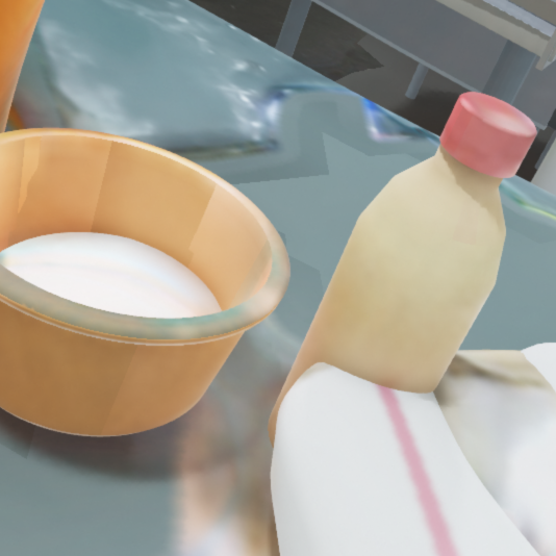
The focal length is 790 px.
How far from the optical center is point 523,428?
0.957 feet

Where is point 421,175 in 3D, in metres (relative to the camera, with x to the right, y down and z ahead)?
(0.048, -0.034, 0.258)

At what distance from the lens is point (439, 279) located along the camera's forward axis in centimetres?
25.5

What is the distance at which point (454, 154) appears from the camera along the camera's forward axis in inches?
9.67

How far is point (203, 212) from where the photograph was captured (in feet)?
1.147

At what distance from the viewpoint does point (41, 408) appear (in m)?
0.286

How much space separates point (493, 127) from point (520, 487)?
0.410ft

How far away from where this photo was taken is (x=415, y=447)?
0.261 meters

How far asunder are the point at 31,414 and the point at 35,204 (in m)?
0.093

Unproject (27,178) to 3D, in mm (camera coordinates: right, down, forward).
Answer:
(-97, -40, 332)

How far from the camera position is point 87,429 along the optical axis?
0.960ft

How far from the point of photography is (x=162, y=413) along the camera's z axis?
0.300m

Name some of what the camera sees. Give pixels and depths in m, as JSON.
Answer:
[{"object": "small orange tub", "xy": [134, 270], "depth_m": 0.345}]
